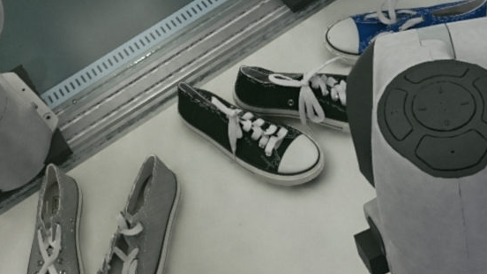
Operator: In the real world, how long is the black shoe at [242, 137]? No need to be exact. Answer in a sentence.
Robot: At full length, the black shoe at [242, 137] measures close to 10 inches.
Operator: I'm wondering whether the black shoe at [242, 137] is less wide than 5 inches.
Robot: Yes
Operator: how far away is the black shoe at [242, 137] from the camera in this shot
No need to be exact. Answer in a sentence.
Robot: The black shoe at [242, 137] sits 42 inches from the camera.
